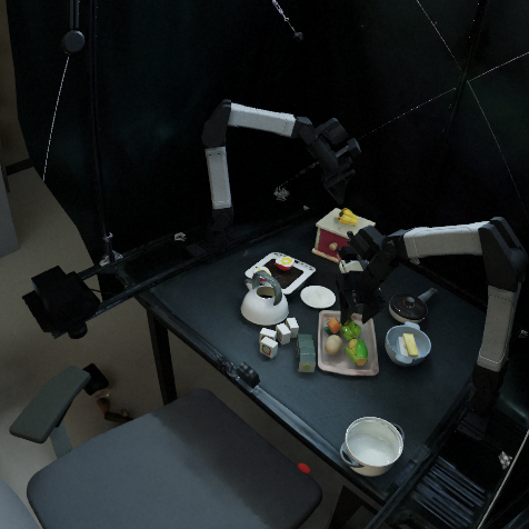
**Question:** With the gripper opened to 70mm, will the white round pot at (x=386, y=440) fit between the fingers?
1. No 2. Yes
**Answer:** 1

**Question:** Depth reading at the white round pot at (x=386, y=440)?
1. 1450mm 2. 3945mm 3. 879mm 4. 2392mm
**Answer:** 3

